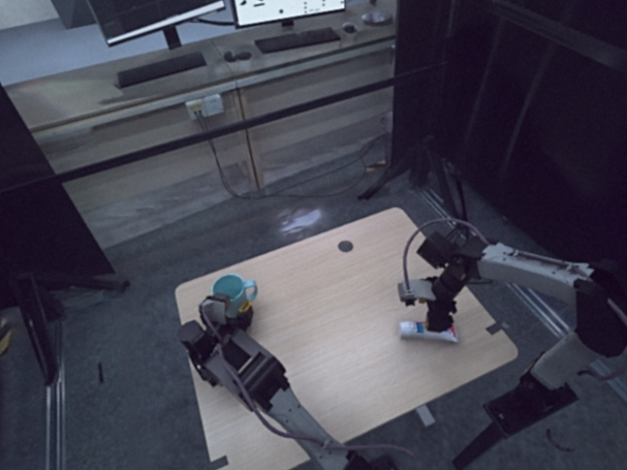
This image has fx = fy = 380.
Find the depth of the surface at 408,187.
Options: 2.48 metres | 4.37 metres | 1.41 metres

2.48 metres

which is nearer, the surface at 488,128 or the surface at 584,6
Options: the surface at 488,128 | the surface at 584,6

the surface at 584,6

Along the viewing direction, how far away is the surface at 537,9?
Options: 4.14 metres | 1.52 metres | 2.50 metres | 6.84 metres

1.52 metres

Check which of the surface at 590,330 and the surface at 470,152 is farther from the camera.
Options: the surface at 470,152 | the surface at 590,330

the surface at 470,152

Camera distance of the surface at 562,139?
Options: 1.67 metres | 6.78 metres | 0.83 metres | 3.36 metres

1.67 metres

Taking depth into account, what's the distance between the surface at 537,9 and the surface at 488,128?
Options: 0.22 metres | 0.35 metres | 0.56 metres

0.56 metres

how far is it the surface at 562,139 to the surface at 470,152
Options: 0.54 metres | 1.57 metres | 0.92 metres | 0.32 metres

0.54 metres

